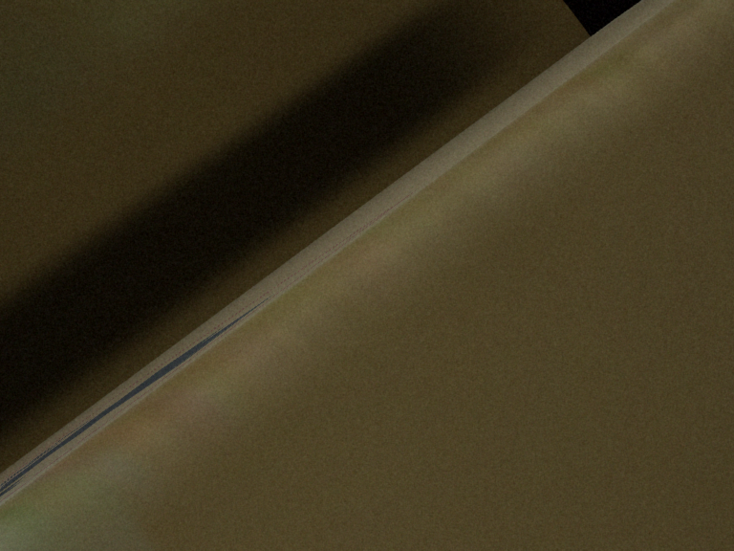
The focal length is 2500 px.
Depth-wise, which is further back, the surface at (118, 300) or the surface at (650, 380)?

The surface at (118, 300)

Range to the surface at (709, 23)? [metres] A rough figure will do.

About 0.33 m

please estimate depth for the surface at (401, 143)
[metres] A rough figure will do.

About 0.51 m

How far off is the surface at (563, 99) from whoever took this picture? [metres] A rough figure will do.

About 0.31 m

Please give distance of the surface at (118, 300) from the surface at (261, 337). [metres] A rough figure will do.

About 0.19 m

Length of the straight line joining the surface at (519, 300) and the surface at (709, 23)? [metres] A rough figure will do.

About 0.06 m

For this image, determine the depth of the surface at (519, 300). [metres] A rough figure will do.

About 0.29 m

Say the depth of the surface at (261, 337). [metres] A rough figure will do.

About 0.27 m

